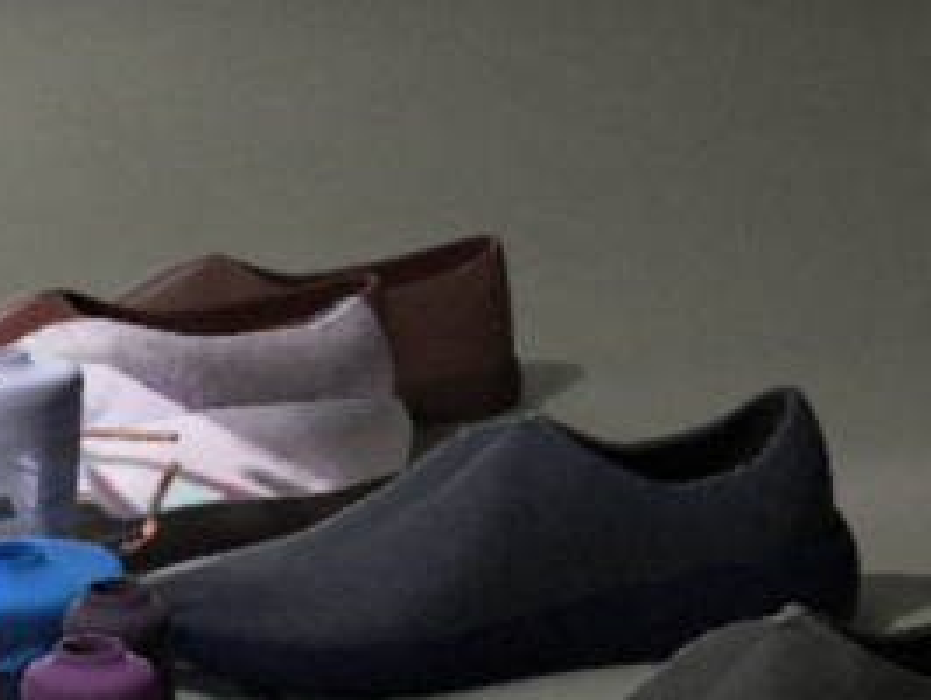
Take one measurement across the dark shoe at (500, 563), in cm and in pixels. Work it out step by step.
Physical size ≈ 9.5 cm
Edge pixels: (480, 424), (518, 678)
Size in the image = sqrt((518 - 480)^2 + (678 - 424)^2) = 257 px
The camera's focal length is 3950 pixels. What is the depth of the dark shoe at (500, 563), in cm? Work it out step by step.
Depth = focal length * physical size / size in the image = 3950 * 9.5 / 257 = 146.0 cm
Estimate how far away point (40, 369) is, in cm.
136.4
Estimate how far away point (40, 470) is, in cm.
135.6
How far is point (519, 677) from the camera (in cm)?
136.7
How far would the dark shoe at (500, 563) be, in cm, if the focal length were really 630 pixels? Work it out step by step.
Depth = focal length * physical size / size in the image = 630 * 9.5 / 257 = 23.3 cm
